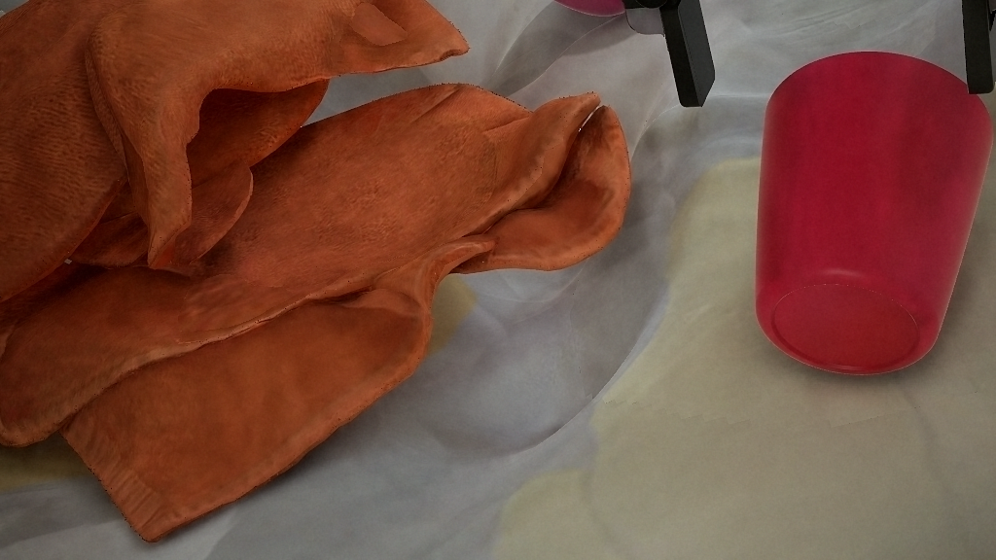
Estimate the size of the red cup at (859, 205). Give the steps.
Real size ≈ 10.4 cm
Endpoints: (819, 368), (897, 53)
Size in pixels = sqrt((897 - 819)^2 + (368 - 53)^2) = 325 px
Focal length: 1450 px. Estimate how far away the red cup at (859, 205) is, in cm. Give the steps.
Distance = focal length * real size / size in pixels = 1450 * 10.4 / 325 = 46.4 cm
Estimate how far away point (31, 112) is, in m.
0.634
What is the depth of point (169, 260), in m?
0.607
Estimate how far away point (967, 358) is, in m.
0.463
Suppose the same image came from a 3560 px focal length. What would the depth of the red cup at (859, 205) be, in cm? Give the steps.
Distance = focal length * real size / size in pixels = 3560 * 10.4 / 325 = 113.9 cm
